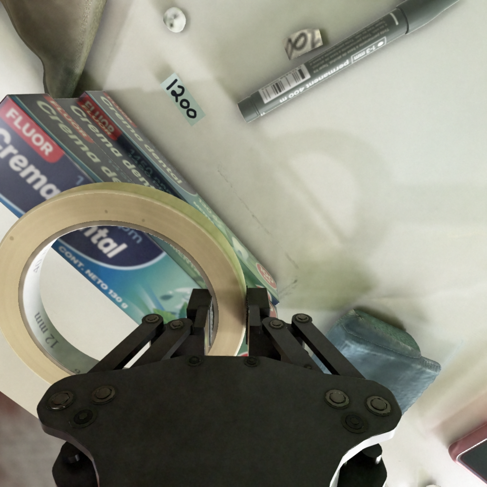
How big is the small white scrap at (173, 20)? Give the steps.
Actual span ≈ 1.2 cm
Edge pixels: (167, 27), (182, 12)
Span in the image = √((182 - 167)² + (27 - 12)²) = 21 px
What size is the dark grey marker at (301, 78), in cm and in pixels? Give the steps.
Actual span ≈ 10.7 cm
Edge pixels: (241, 114), (405, 17)
Span in the image = √((405 - 241)² + (114 - 17)²) = 191 px
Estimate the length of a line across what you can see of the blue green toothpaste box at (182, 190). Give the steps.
Actual span ≈ 18.2 cm
Edge pixels: (88, 90), (278, 291)
Span in the image = √((278 - 88)² + (291 - 90)²) = 277 px
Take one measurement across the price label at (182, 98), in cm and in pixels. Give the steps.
Actual span ≈ 1.2 cm
Edge pixels: (175, 105), (190, 93)
Span in the image = √((190 - 175)² + (105 - 93)²) = 19 px
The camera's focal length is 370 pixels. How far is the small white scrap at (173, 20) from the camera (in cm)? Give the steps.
Distance = focal length × actual span / span in the image = 370 × 1.2 / 21 = 21.1 cm
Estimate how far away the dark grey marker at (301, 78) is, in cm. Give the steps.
Distance = focal length × actual span / span in the image = 370 × 10.7 / 191 = 20.7 cm
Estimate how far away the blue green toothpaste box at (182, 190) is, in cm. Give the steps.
Distance = focal length × actual span / span in the image = 370 × 18.2 / 277 = 24.3 cm
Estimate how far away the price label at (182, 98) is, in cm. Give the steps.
Distance = focal length × actual span / span in the image = 370 × 1.2 / 19 = 23.4 cm
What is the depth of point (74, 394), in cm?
9.4
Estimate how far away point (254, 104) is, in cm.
23.3
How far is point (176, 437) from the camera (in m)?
0.084
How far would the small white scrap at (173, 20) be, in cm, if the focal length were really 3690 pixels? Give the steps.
Distance = focal length × actual span / span in the image = 3690 × 1.2 / 21 = 210.9 cm
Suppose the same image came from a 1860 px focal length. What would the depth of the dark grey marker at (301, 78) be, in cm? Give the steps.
Distance = focal length × actual span / span in the image = 1860 × 10.7 / 191 = 104.2 cm
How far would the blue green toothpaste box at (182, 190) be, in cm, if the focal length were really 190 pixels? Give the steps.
Distance = focal length × actual span / span in the image = 190 × 18.2 / 277 = 12.5 cm
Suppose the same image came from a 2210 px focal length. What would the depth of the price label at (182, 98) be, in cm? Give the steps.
Distance = focal length × actual span / span in the image = 2210 × 1.2 / 19 = 139.6 cm
